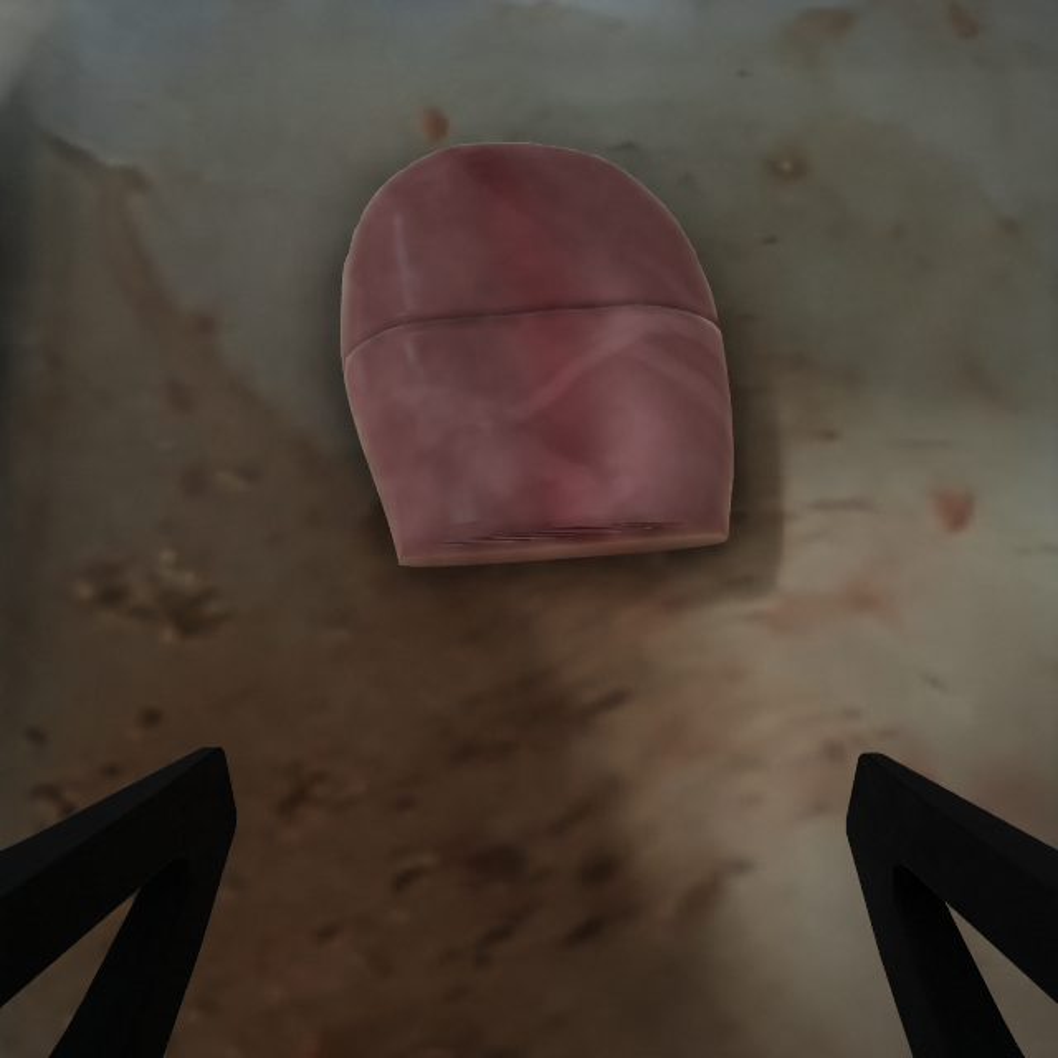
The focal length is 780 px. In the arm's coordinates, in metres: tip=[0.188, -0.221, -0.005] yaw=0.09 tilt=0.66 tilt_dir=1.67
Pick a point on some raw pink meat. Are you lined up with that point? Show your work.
Raw pink meat: pixel (627, 433)
Going straight down, the gripper lands at: (542, 765)
Gap right in the image ≈ 0.017 m
Gap up in the image ≈ 0.066 m
Image right, in the arm's axes = (cos(yaw), sin(yaw)) = (cos(0.09), sin(0.09)) = (0.996, 0.090)
Image up, in the arm's axes = (-sin(yaw), cos(yaw)) = (-0.090, 0.996)
Move = gap right * image right + gap up * image up = 0.017 * (0.996, 0.090) + 0.066 * (-0.090, 0.996) = (0.011, 0.067) m
Goal = tip + move = (0.188, -0.221) + (0.011, 0.067) = (0.199, -0.154) m
Length of the move = sqrt(0.011^2 + 0.067^2) = 0.068 m
Lined up (within 0.02 m)? 0.068 >= 0.02, so no
